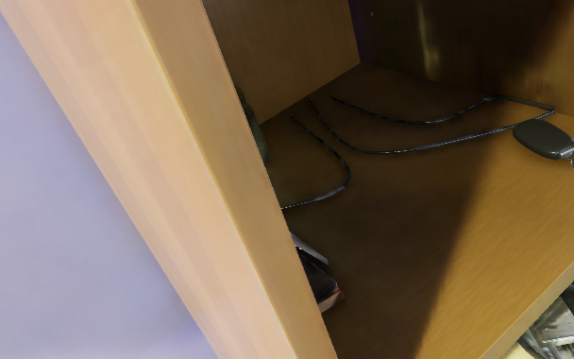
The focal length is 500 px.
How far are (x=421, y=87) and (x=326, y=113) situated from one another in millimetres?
112

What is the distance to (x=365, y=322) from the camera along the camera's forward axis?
334mm

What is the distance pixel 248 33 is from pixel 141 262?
0.302 m

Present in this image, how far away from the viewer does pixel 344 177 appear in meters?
0.468

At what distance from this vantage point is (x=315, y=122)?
564 millimetres

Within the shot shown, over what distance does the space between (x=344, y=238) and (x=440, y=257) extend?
0.079 m

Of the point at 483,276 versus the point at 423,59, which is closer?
the point at 483,276

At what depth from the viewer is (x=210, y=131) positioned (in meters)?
0.134

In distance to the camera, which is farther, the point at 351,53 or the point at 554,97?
the point at 351,53

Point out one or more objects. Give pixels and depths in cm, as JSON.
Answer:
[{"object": "padlock", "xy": [565, 327], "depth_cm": 39.7}, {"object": "key fob", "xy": [546, 137], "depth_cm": 41.0}]

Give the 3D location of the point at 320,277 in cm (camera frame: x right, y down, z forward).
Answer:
(2.4, 7.1, 35.8)

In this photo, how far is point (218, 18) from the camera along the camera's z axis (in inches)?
20.49

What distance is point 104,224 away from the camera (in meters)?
0.564

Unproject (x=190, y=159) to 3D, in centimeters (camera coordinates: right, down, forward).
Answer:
(-2.9, -0.6, 15.0)

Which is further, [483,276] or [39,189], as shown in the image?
[39,189]

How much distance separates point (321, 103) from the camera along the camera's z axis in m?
0.596

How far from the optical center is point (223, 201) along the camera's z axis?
0.146 m

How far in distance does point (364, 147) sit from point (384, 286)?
181 millimetres
